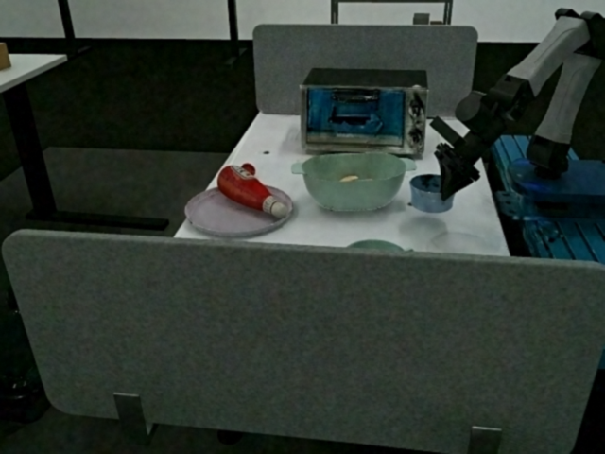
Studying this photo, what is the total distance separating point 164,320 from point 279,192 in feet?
2.654

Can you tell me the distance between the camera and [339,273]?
699 millimetres

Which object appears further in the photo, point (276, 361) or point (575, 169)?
point (575, 169)

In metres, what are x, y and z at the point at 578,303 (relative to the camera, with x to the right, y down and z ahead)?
(0.318, 0.088, 0.673)

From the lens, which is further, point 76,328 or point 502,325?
point 76,328

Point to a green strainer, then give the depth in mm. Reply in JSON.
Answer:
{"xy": [330, 190], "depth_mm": 1399}

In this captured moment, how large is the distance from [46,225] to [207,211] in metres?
1.496

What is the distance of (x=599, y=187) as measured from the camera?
1.348 meters

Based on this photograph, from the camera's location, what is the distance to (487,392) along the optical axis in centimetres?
75.6

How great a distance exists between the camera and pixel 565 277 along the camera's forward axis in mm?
659

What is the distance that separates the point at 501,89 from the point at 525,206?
0.329 meters

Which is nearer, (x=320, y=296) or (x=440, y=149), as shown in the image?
(x=320, y=296)

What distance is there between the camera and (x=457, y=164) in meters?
1.233

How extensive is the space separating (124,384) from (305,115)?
3.620ft

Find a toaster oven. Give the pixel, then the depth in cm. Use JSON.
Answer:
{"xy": [382, 104], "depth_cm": 170.3}

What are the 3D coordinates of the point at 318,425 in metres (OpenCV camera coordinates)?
(0.022, 0.281, 0.828)

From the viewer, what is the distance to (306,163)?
1501 mm

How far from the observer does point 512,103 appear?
119.7cm

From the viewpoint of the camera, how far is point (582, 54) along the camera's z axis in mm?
1332
